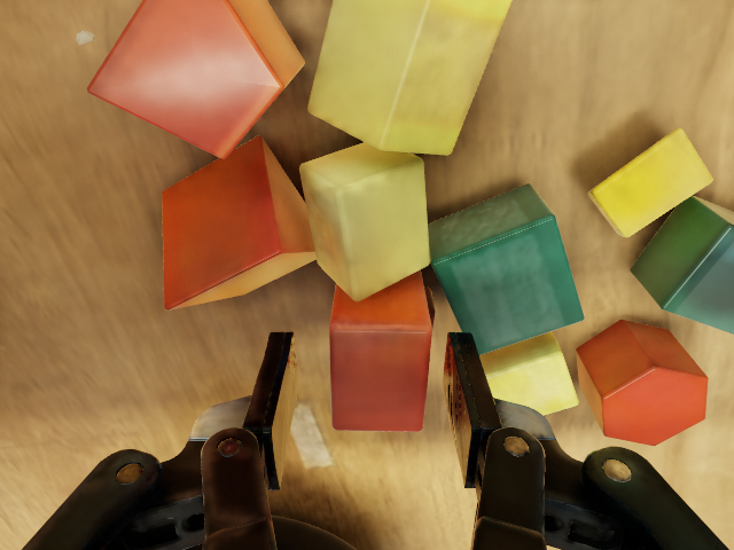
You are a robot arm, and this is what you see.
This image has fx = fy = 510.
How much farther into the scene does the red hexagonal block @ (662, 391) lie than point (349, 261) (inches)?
That's about 1.5 in.
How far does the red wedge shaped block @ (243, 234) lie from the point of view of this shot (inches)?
Somewhere near 5.6 in.
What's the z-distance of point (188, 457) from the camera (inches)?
Close to 4.3 in.
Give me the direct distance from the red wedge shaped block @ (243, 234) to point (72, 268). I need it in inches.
That's roughly 3.4 in.
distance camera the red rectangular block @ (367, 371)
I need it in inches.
It's roughly 5.4 in from the lens.
